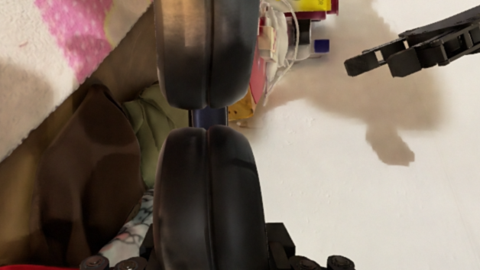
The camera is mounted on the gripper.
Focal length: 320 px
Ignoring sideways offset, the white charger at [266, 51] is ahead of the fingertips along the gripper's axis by 40.7 centimetres.
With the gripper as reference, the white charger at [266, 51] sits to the right.
